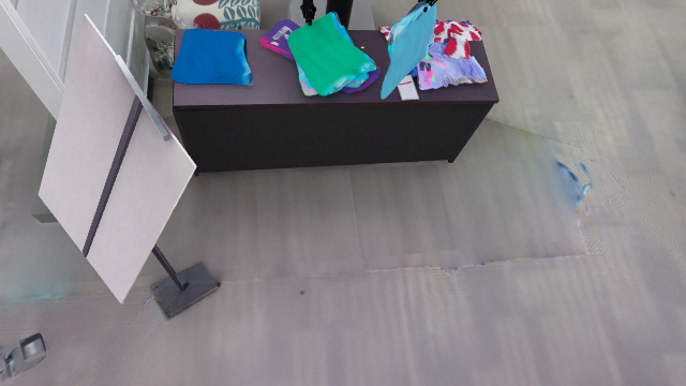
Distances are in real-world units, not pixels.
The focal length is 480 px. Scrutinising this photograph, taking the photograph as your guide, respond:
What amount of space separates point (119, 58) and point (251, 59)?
957 mm

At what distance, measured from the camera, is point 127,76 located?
3.643 ft

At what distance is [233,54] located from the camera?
202.8 centimetres

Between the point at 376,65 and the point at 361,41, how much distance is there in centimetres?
14.9

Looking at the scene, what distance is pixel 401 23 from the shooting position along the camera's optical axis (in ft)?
5.37

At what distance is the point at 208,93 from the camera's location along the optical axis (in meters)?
1.94

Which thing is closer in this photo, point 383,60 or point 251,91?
point 251,91

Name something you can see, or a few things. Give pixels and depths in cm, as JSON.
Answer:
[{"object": "folded green shirt", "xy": [333, 63], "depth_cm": 204.3}, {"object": "lavender shirt", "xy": [438, 75], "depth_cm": 207.9}, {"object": "sign stand", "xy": [114, 186], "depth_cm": 128.5}, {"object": "folded blue shirt", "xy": [197, 49], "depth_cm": 201.4}]

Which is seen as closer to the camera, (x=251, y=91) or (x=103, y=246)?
(x=103, y=246)

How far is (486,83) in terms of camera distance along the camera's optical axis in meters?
2.15

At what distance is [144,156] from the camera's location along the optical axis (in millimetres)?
1163

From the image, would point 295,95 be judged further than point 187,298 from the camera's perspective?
No

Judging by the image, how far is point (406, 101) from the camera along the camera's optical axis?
6.732 feet

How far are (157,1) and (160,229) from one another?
1541 mm

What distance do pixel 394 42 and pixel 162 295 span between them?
150.4 centimetres

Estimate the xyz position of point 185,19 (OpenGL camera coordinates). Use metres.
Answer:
(-0.779, 0.859, -2.360)

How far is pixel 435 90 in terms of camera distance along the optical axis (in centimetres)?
209.6

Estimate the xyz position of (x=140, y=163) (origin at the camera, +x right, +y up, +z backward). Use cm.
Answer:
(-50.2, 7.3, -118.0)
